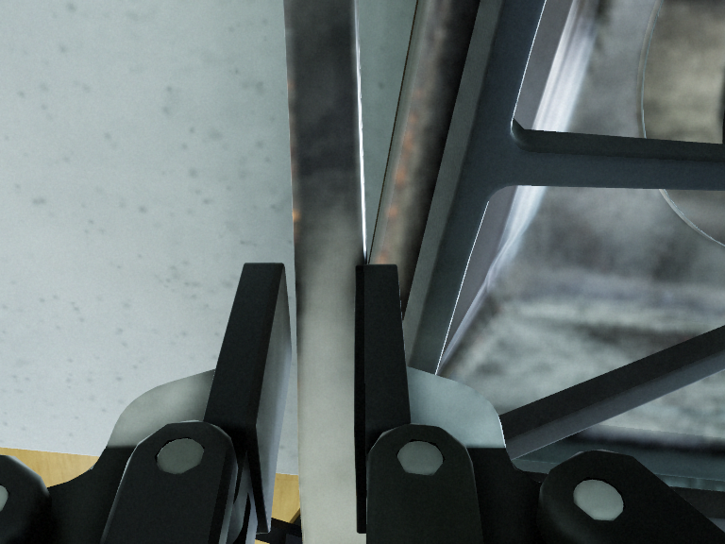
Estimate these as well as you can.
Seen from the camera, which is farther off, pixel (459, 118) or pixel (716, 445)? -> pixel (716, 445)
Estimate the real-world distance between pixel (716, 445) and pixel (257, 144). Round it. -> around 8 inches
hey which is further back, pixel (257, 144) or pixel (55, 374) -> pixel (55, 374)
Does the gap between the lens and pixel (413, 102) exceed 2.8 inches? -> yes
